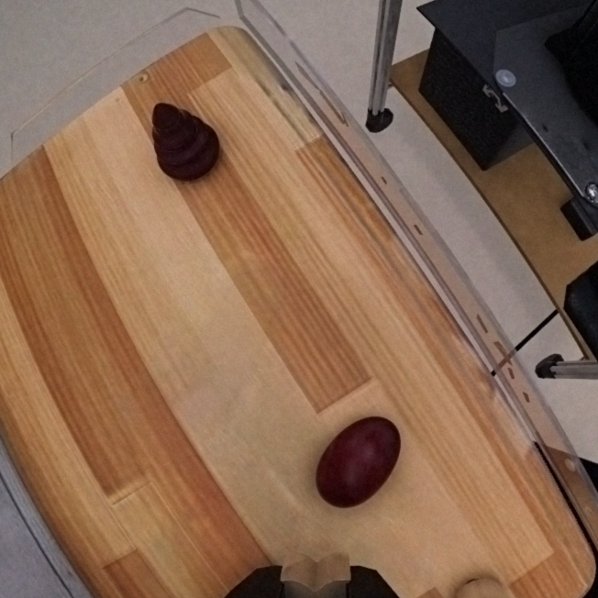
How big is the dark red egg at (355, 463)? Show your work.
Real span ≈ 4.7 cm
Endpoints: (321, 498), (395, 425)
Apparent span = √((395 - 321)² + (498 - 425)²) = 104 px
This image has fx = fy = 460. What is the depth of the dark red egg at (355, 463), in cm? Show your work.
Distance from the camera = focal length · real span / apparent span = 460 · 4.7 / 104 = 20.8 cm
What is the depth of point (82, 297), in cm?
21.7
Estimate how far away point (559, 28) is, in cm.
20.3
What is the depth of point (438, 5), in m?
0.207
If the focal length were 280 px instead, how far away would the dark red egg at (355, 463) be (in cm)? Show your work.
Distance from the camera = focal length · real span / apparent span = 280 · 4.7 / 104 = 12.7 cm
